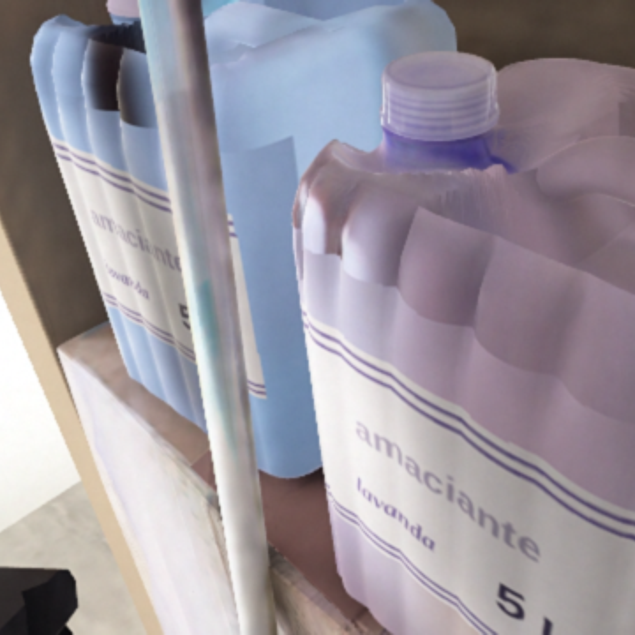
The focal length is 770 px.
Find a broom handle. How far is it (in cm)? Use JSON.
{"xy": [196, 184], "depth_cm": 29.2}
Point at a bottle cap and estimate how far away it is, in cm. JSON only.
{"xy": [470, 110], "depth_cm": 29.3}
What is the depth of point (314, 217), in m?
0.26
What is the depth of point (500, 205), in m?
0.26
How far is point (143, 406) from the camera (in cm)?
52.4
